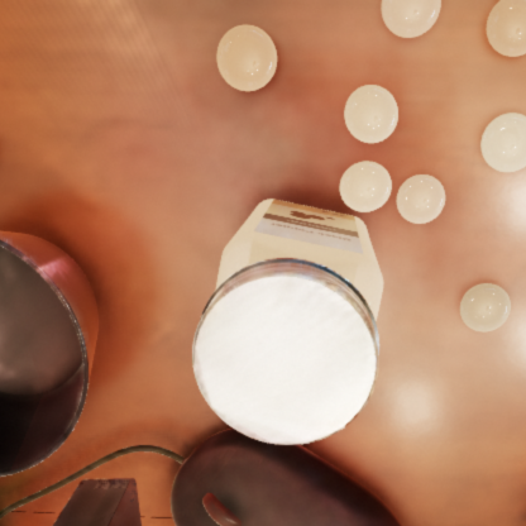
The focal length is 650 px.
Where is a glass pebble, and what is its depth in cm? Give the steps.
Location: (358, 195)
Edges: (347, 204), (384, 167)
Apparent span = √((384 - 347)² + (204 - 167)²) = 52 px
Physical span ≈ 1.9 cm
Distance = focal length × physical span / apparent span = 650 × 1.9 / 52 = 23.8 cm
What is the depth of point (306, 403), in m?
0.151
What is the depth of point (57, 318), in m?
0.256
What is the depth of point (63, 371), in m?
0.262
